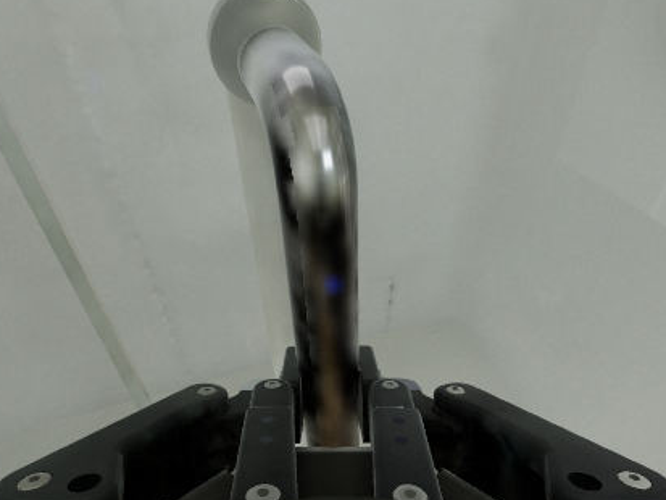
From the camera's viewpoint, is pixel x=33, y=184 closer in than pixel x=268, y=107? no
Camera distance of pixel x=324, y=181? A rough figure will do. Around 11 centimetres.
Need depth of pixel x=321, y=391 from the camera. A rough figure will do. It's 15 centimetres away.
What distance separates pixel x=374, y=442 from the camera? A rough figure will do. It's about 10 centimetres away.
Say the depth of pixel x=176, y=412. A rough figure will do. Around 11 centimetres.
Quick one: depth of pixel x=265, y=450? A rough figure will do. Depth: 9 centimetres.
